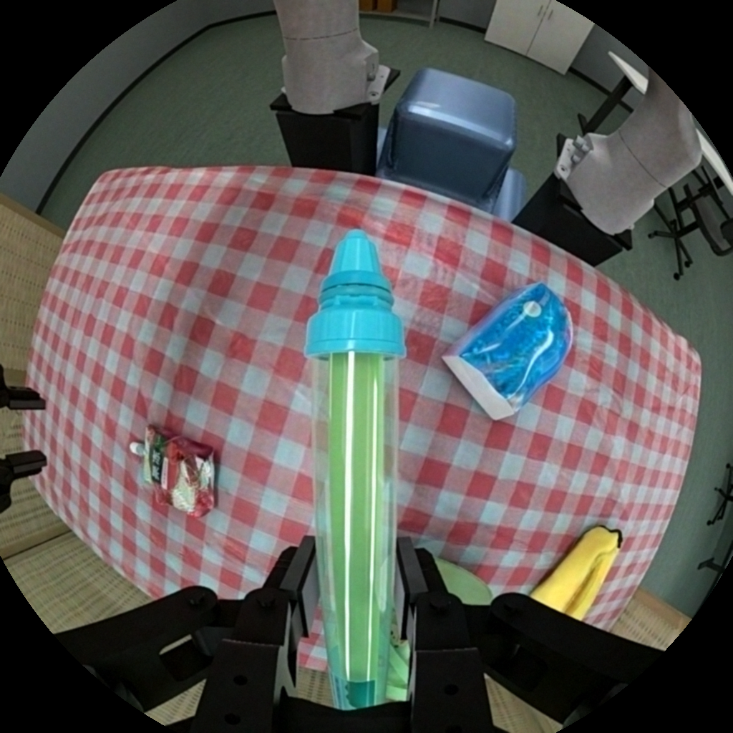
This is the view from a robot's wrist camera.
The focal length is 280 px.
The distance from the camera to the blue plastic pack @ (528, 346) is 231 millimetres.
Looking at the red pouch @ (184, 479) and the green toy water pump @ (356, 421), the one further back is the red pouch.
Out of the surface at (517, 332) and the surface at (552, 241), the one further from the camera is the surface at (552, 241).
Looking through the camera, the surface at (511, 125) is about 301 millimetres away.
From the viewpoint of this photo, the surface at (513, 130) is 303 millimetres away.
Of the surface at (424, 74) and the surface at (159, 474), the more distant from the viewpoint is the surface at (424, 74).
